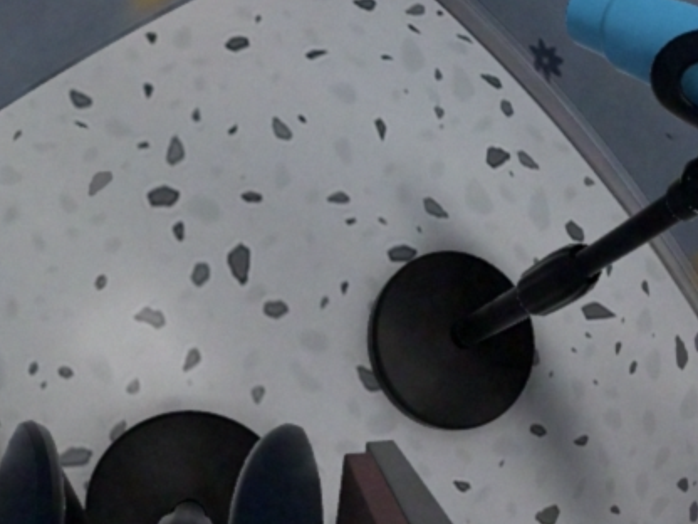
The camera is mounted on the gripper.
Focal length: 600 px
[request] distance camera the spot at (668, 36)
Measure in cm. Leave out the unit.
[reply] 15.4
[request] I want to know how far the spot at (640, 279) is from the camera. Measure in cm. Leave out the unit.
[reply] 43.6
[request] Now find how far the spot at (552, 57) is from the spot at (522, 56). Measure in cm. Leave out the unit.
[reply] 3.1
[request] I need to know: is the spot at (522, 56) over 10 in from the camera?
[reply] Yes.
